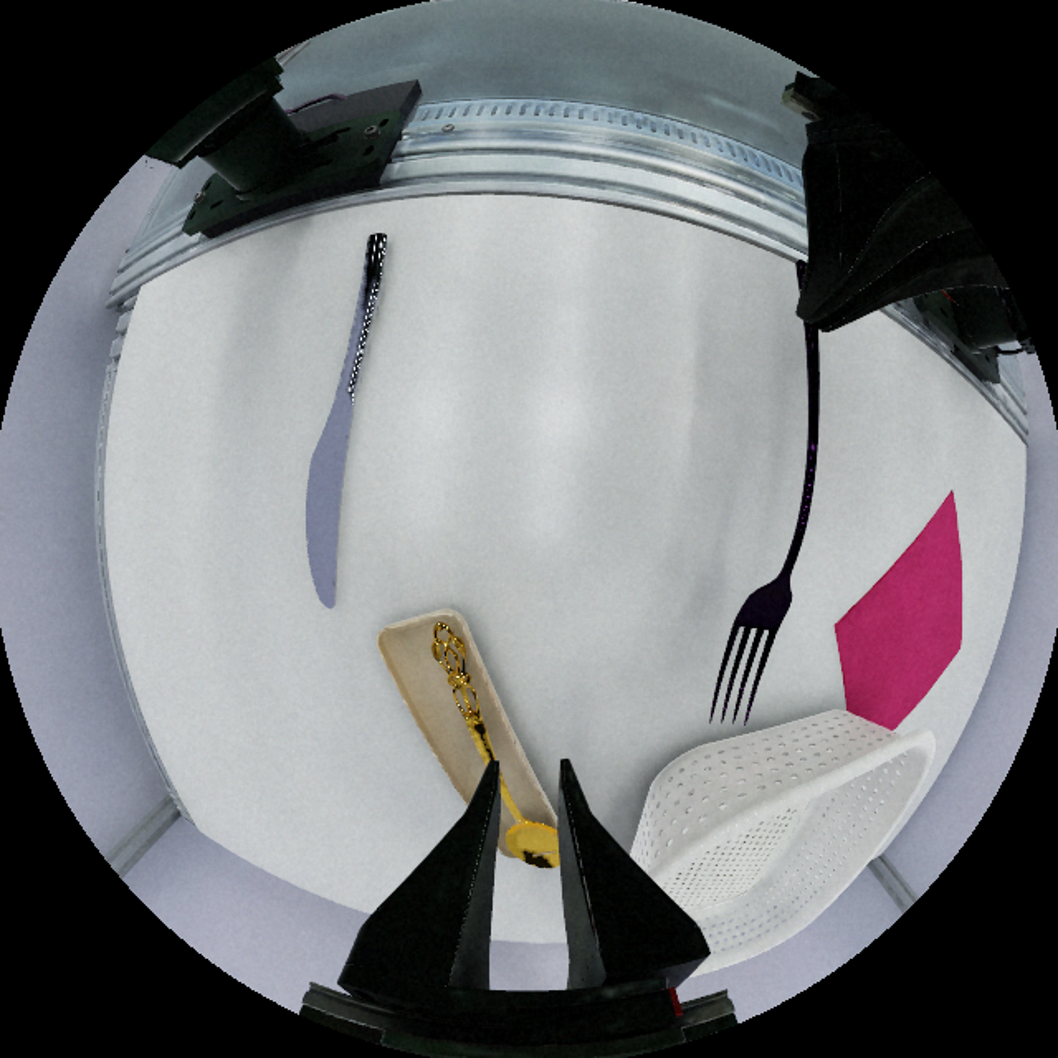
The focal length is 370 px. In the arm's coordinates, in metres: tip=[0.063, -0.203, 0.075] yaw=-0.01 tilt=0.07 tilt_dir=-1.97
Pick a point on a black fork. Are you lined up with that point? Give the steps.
Black fork: at (772, 599)
Spot straight below the gripper: (534, 674)
Gap right in the picture ≈ 0.096 m
Gap up in the picture ≈ 0.060 m
Picture right, in the arm's axes = (cos(yaw), sin(yaw)) = (cos(-0.01), sin(-0.01)) = (1.000, -0.010)
Picture up, in the arm's axes = (-sin(yaw), cos(yaw)) = (0.010, 1.000)
Move = gap right · picture right + gap up · picture up = 0.096 · (1.000, -0.010) + 0.060 · (0.010, 1.000) = (0.097, 0.059) m
Goal = tip + move = (0.063, -0.203) + (0.097, 0.059) = (0.160, -0.144) m
Distance to move = √(0.097² + 0.059²) = 0.114 m
Lined up (within 0.02 m)? 0.114 ≥ 0.02, so no
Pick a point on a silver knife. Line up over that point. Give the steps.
Silver knife: at (333, 471)
Spot straight below the gripper: (534, 674)
Gap right in the picture ≈ -0.109 m
Gap up in the picture ≈ 0.113 m
Picture right, in the arm's axes = (cos(yaw), sin(yaw)) = (cos(-0.01), sin(-0.01)) = (1.000, -0.010)
Picture up, in the arm's axes = (-sin(yaw), cos(yaw)) = (0.010, 1.000)
Move = gap right · picture right + gap up · picture up = -0.109 · (1.000, -0.010) + 0.113 · (0.010, 1.000) = (-0.108, 0.114) m
Goal = tip + move = (0.063, -0.203) + (-0.108, 0.114) = (-0.045, -0.089) m
Distance to move = √((-0.108)² + 0.114²) = 0.157 m
Lined up before moving (within 0.02 m)? 0.157 ≥ 0.02, so no
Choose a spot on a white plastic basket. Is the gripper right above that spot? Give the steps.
White plastic basket: at (671, 837)
Spot straight below the gripper: (534, 674)
Gap right in the picture ≈ 0.073 m
Gap up in the picture ≈ -0.072 m
Picture right, in the arm's axes = (cos(yaw), sin(yaw)) = (cos(-0.01), sin(-0.01)) = (1.000, -0.010)
Picture up, in the arm's axes = (-sin(yaw), cos(yaw)) = (0.010, 1.000)
Move = gap right · picture right + gap up · picture up = 0.073 · (1.000, -0.010) + (-0.072) · (0.010, 1.000) = (0.072, -0.073) m
Goal = tip + move = (0.063, -0.203) + (0.072, -0.073) = (0.135, -0.276) m
Distance to move = √(0.072² + (-0.073)²) = 0.103 m
Lined up (within 0.02 m)? 0.103 ≥ 0.02, so no
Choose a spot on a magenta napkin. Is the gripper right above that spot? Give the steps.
Magenta napkin: at (893, 660)
Spot straight below the gripper: (534, 674)
Gap right in the picture ≈ 0.301 m
Gap up in the picture ≈ -0.029 m (as if seen from straight overhead; perspective puts the point's pixel above the landing spot)
Picture right, in the arm's axes = (cos(yaw), sin(yaw)) = (cos(-0.01), sin(-0.01)) = (1.000, -0.010)
Picture up, in the arm's axes = (-sin(yaw), cos(yaw)) = (0.010, 1.000)
Move = gap right · picture right + gap up · picture up = 0.301 · (1.000, -0.010) + (-0.029) · (0.010, 1.000) = (0.301, -0.032) m
Goal = tip + move = (0.063, -0.203) + (0.301, -0.032) = (0.364, -0.235) m
Distance to move = √(0.301² + (-0.032)²) = 0.303 m
Lined up (within 0.02 m)? 0.303 ≥ 0.02, so no
